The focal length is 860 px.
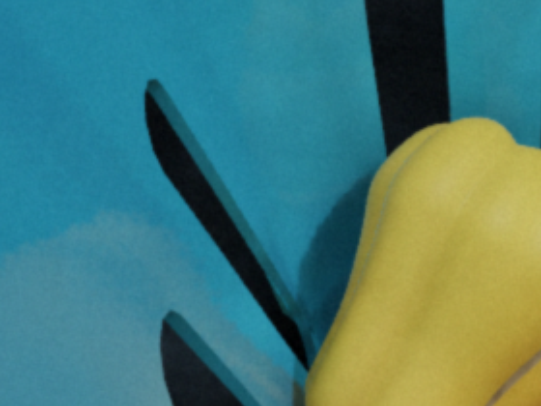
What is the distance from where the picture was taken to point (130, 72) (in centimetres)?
10.5

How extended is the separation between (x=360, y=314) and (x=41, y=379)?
74 mm

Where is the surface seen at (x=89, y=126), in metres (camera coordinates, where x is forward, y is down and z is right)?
(0.090, -0.008, -0.018)

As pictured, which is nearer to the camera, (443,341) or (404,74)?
(443,341)

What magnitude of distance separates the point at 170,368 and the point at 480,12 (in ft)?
0.31

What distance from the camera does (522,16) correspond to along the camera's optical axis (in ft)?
0.49

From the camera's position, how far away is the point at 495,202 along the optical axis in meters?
0.13

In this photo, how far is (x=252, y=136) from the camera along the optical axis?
14.7 centimetres

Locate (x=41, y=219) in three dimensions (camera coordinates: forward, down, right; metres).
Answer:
(0.075, 0.001, -0.019)

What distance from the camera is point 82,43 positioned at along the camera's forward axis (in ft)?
0.30

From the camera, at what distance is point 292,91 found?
150 millimetres

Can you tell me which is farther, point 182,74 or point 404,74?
point 404,74

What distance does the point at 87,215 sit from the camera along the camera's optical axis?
84 mm

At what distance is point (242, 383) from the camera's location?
0.387ft

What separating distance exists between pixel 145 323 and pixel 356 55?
0.07 meters

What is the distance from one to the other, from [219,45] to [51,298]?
7.2 cm
